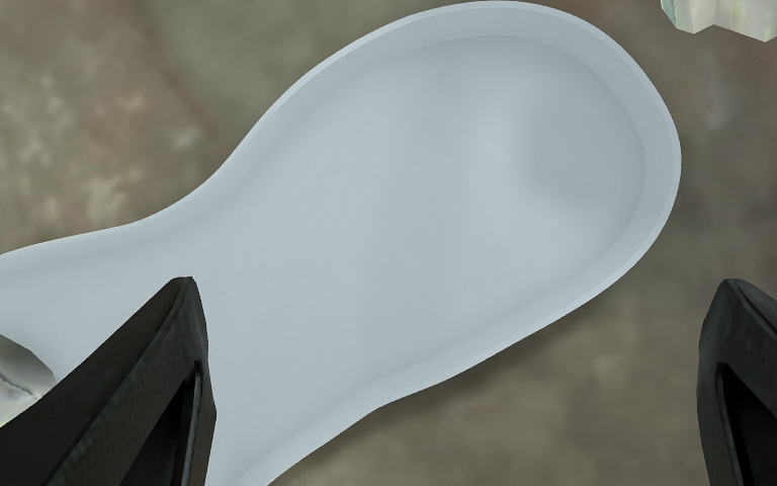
What is the depth value of point (13, 358), in mm?
approximately 233 mm

Please report the left/right offset of point (597, 252) from the gripper. [mm]
right by 52 mm

the depth at point (277, 207), in mm?
approximately 235 mm

right shift needed to reach point (13, 358)?
no

